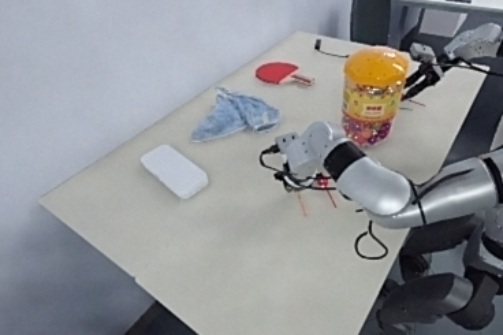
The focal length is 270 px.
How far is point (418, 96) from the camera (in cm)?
90.5
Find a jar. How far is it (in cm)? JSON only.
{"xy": [369, 127], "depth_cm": 70.1}
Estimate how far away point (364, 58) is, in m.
0.621
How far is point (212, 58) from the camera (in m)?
0.986
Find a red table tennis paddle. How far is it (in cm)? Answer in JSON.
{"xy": [276, 77], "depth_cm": 100.3}
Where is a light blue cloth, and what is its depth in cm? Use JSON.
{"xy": [230, 121], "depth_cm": 83.7}
